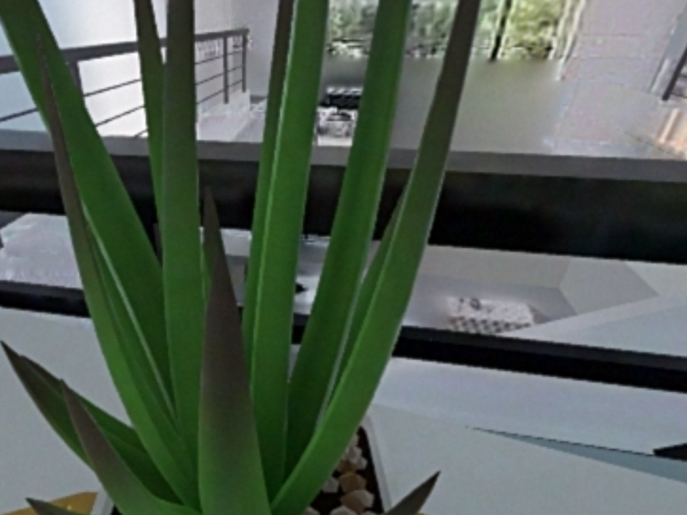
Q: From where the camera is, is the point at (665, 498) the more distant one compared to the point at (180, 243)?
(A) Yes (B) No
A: (A)
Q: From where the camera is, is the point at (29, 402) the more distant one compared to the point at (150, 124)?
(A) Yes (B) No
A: (A)
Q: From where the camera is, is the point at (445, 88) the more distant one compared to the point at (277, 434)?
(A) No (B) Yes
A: (A)
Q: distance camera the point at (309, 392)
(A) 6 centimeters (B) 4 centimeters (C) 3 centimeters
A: (A)
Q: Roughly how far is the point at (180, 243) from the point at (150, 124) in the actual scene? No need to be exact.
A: 3 centimeters
